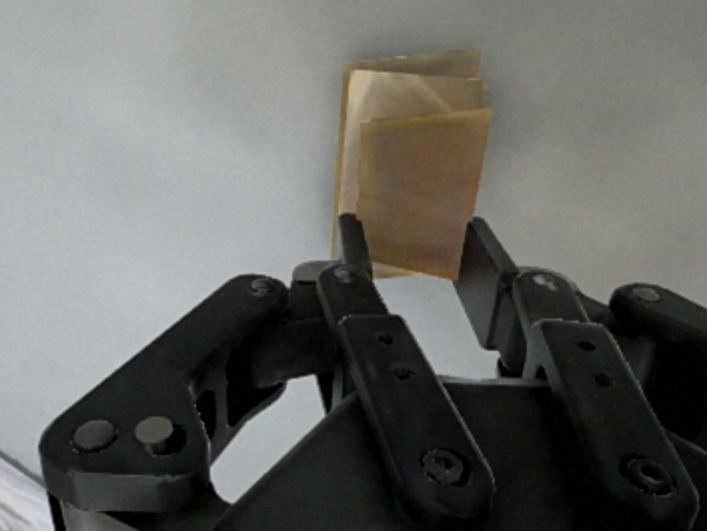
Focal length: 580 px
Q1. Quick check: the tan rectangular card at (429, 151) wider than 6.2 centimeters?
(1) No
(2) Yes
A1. 1

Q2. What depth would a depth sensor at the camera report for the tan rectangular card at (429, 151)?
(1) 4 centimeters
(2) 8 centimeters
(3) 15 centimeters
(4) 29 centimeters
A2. 3

